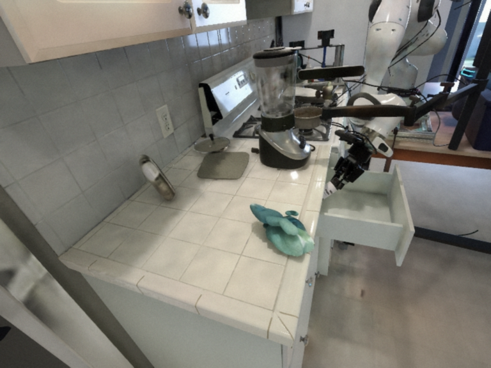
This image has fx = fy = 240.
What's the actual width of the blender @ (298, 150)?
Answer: Just about 19.0 centimetres.
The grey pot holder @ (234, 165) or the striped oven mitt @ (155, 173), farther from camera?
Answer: the grey pot holder
